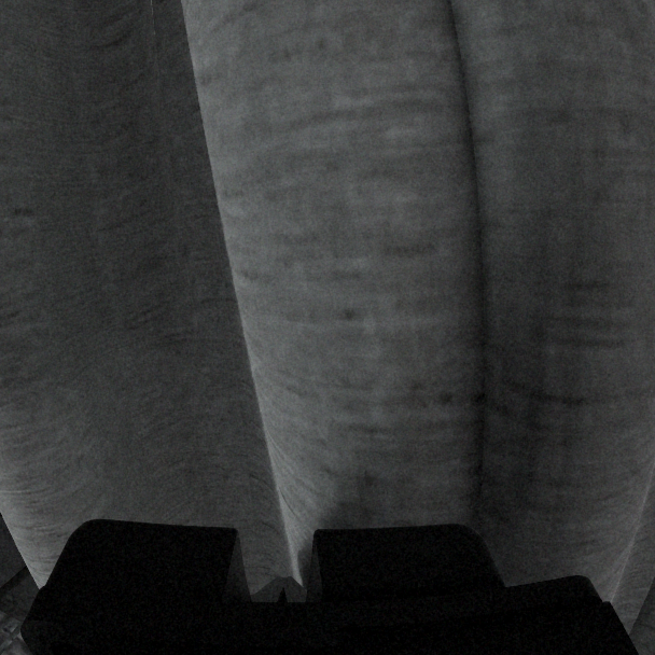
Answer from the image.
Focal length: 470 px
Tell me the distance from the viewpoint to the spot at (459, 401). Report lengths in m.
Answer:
0.088 m
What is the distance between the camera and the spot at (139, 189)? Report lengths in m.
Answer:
0.207 m
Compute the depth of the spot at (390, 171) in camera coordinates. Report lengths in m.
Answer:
0.075 m
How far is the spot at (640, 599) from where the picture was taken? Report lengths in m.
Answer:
0.189 m
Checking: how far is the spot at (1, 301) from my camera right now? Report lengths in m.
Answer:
0.139 m
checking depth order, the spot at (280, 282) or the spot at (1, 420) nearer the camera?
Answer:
The spot at (280, 282)
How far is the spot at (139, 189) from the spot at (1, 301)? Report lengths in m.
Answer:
0.092 m
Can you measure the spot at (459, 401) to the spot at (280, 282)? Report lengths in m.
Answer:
0.042 m
